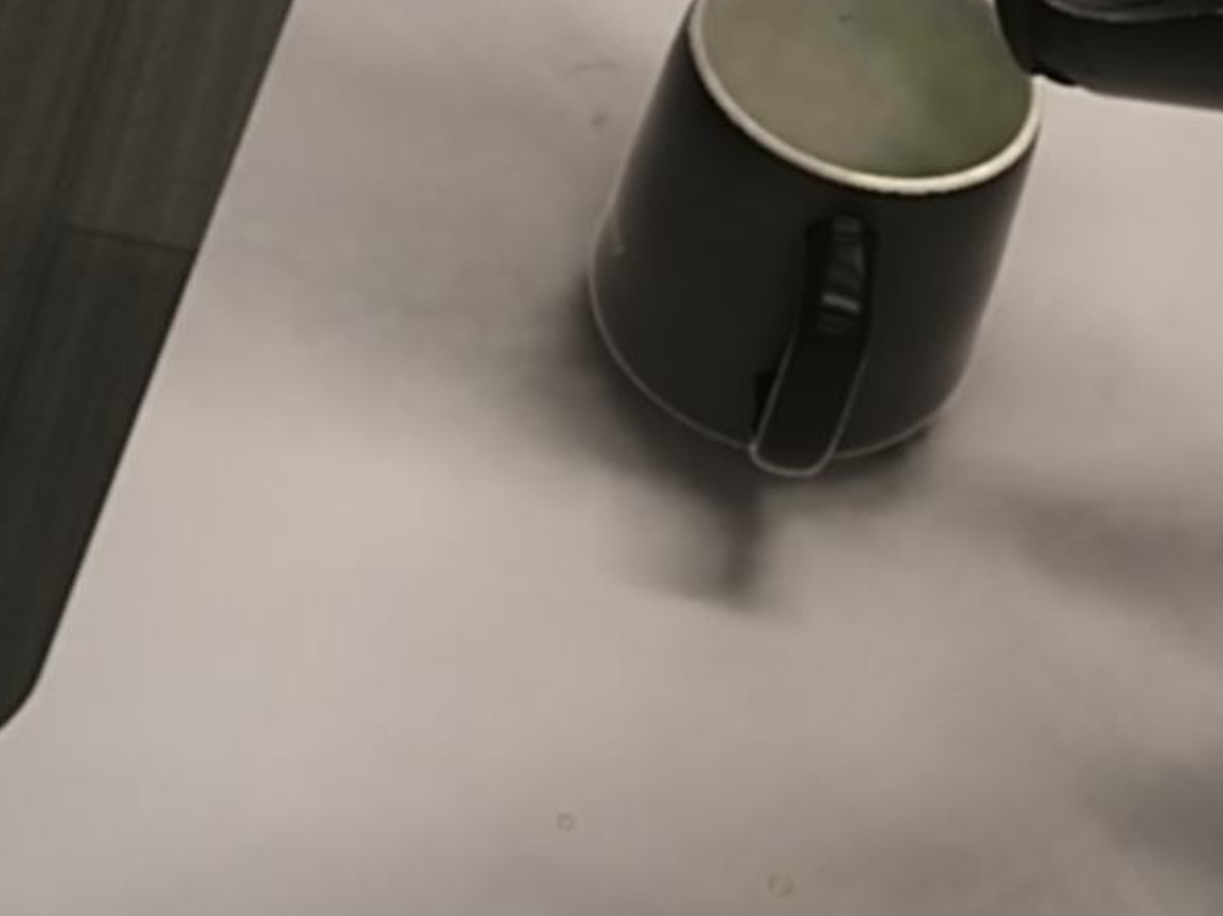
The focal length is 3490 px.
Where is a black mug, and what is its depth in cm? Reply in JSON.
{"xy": [830, 67], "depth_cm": 83.0}
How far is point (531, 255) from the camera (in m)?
0.83
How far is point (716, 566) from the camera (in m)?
0.78
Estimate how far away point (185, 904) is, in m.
0.69
